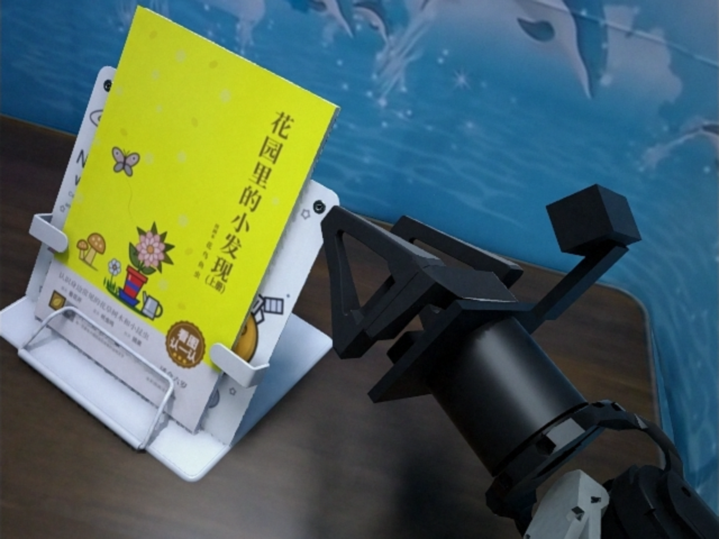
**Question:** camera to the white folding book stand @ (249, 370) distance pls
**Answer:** The depth is 0.436 metres.

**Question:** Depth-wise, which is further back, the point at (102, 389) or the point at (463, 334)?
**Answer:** The point at (102, 389), by depth.

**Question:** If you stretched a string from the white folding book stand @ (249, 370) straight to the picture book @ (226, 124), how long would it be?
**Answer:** The distance is about 0.159 metres.

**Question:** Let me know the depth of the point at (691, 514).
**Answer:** 0.268 metres.

